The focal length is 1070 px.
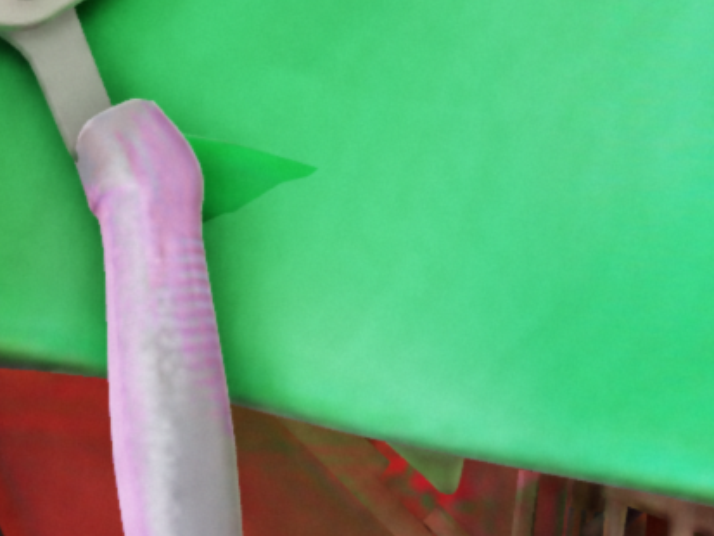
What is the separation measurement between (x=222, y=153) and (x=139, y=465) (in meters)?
0.05

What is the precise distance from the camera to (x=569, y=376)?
142mm

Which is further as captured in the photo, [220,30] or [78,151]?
[220,30]

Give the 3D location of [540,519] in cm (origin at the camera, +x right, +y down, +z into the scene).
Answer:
(7.7, 10.8, 47.5)

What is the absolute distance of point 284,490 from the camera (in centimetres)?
43.3

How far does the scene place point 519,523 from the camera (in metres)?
0.46

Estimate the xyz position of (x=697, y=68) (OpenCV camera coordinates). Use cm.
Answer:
(5.0, -3.0, 17.0)

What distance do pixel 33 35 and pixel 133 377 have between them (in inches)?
2.06

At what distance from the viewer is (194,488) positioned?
130mm

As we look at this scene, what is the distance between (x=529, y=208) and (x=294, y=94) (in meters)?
0.04

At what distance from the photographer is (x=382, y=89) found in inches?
6.76

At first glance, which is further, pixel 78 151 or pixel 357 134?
pixel 357 134

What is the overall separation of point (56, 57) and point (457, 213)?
63 millimetres

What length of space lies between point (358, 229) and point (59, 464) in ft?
0.91

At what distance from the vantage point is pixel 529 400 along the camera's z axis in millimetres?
141

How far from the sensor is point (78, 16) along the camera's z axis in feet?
0.52

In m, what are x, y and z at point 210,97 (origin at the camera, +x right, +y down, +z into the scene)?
(-0.023, -0.026, 0.163)

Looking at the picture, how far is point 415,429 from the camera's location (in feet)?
0.48

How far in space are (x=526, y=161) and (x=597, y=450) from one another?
50 mm

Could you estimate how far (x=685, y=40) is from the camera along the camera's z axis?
6.82 inches
